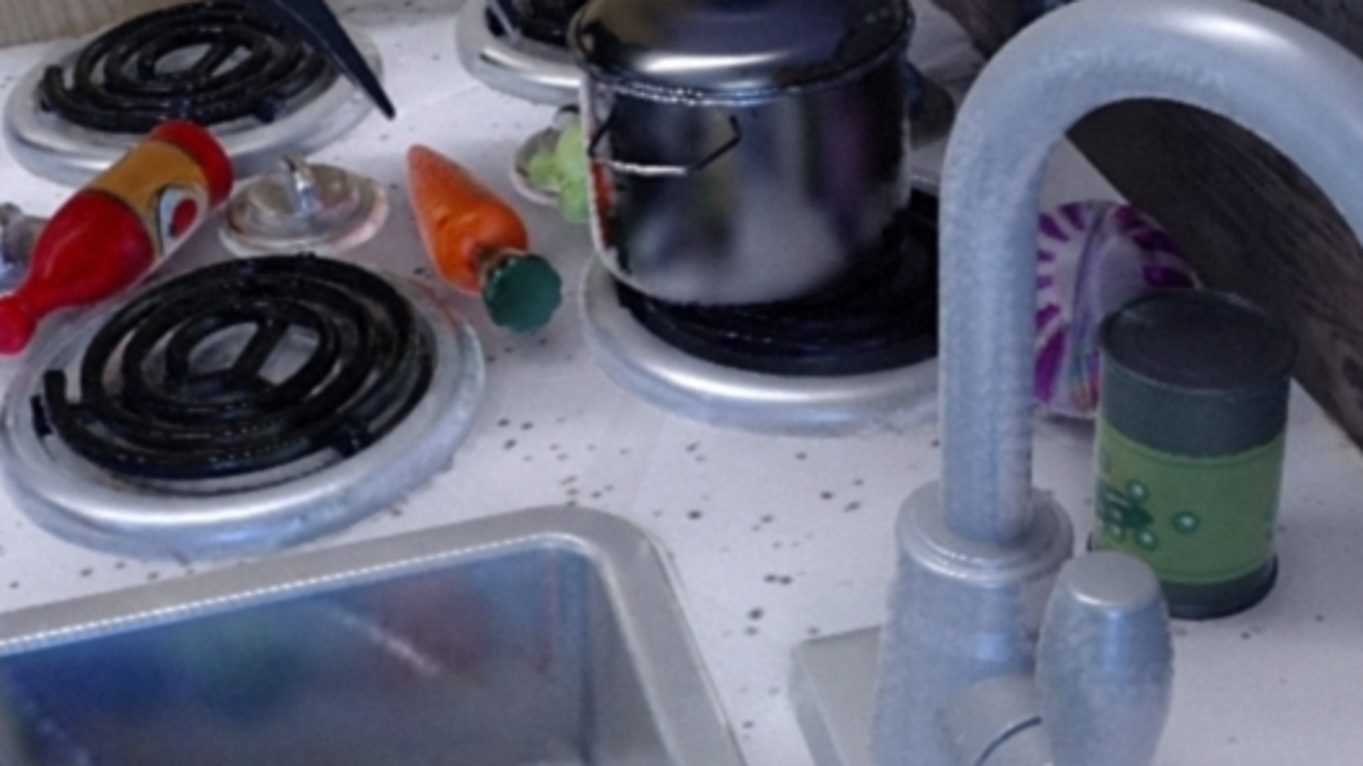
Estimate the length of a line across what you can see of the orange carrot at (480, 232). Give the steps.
Actual span ≈ 2.9 cm
Edges: (440, 273), (509, 204)
Apparent span = √((509 - 440)² + (273 - 204)²) = 98 px
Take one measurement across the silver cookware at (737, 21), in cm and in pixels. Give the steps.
Actual span ≈ 8.8 cm
Edges: (577, 21), (909, 21)
Apparent span = 909 - 577 = 332 px
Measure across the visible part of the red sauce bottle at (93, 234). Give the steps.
Actual span ≈ 3.3 cm
Edges: (62, 201), (137, 281)
Apparent span = √((137 - 62)² + (281 - 201)²) = 110 px
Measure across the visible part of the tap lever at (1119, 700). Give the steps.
Actual span ≈ 2.1 cm
Edges: (1037, 695), (1171, 704)
Apparent span = √((1171 - 1037)² + (704 - 695)²) = 134 px
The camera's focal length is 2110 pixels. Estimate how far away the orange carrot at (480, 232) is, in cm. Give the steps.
Depth = focal length × actual span / apparent span = 2110 × 2.9 / 98 = 62.4 cm
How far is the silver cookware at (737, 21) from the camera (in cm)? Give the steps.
Depth = focal length × actual span / apparent span = 2110 × 8.8 / 332 = 55.9 cm
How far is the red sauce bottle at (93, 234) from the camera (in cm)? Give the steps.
Depth = focal length × actual span / apparent span = 2110 × 3.3 / 110 = 63.3 cm
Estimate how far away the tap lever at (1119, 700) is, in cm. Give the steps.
Depth = focal length × actual span / apparent span = 2110 × 2.1 / 134 = 33.1 cm
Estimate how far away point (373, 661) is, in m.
0.523
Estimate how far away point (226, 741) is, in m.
0.525
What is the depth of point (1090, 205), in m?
0.532
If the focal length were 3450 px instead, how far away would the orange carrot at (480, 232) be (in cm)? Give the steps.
Depth = focal length × actual span / apparent span = 3450 × 2.9 / 98 = 102.1 cm
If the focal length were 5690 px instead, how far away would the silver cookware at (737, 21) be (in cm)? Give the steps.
Depth = focal length × actual span / apparent span = 5690 × 8.8 / 332 = 150.8 cm
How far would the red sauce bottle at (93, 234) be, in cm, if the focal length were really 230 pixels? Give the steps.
Depth = focal length × actual span / apparent span = 230 × 3.3 / 110 = 6.9 cm
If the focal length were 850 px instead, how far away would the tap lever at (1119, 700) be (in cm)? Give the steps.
Depth = focal length × actual span / apparent span = 850 × 2.1 / 134 = 13.3 cm
